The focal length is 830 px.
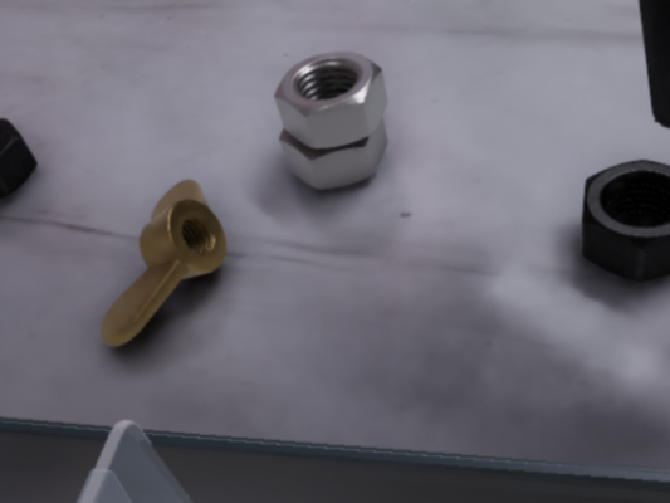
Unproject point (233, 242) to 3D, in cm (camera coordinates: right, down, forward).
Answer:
(-2.5, -0.2, 20.3)

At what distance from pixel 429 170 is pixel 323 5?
0.093 m

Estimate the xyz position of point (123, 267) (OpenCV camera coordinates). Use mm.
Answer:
(-51, 4, 204)

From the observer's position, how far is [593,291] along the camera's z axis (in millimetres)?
171

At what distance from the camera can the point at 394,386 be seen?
0.165m

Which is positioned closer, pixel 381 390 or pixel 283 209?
pixel 381 390

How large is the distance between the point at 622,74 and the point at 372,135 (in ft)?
0.232

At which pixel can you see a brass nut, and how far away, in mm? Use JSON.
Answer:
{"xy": [189, 226], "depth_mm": 194}

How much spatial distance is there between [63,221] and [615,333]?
14.1 cm

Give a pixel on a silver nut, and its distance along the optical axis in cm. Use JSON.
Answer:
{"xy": [352, 106], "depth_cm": 19.1}

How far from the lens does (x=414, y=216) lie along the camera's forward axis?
0.196 metres

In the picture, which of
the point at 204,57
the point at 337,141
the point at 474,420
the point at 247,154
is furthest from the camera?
the point at 204,57

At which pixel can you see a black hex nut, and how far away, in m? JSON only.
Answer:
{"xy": [5, 152], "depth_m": 0.227}

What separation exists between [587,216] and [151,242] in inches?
3.69

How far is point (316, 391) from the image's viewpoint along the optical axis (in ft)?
0.550

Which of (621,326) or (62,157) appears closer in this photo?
(621,326)

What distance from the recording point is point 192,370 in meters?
0.178

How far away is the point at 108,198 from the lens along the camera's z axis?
224 mm

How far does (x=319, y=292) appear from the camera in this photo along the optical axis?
186mm

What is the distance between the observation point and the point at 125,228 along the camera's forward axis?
0.214 meters
